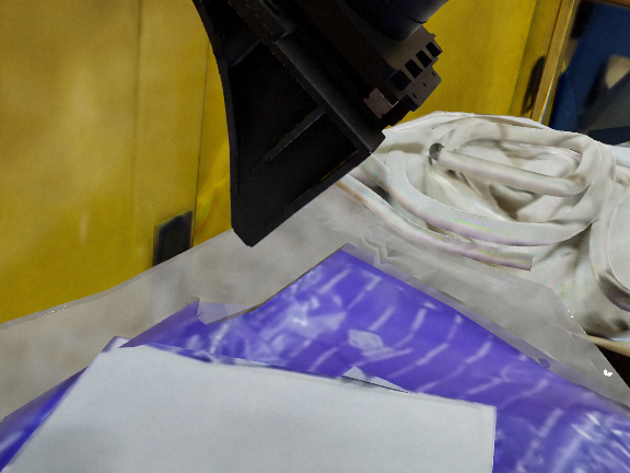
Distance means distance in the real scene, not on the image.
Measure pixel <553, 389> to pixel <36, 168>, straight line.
30.3 cm
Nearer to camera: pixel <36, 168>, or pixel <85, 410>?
pixel <85, 410>
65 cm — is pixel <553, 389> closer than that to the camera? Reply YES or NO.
YES
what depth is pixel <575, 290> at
50.2 cm
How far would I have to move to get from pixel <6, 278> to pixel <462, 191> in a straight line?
30.9 cm
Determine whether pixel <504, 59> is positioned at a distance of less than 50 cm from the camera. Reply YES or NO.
NO
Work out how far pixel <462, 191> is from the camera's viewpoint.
58.0 cm
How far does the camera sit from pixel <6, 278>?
45.9 cm
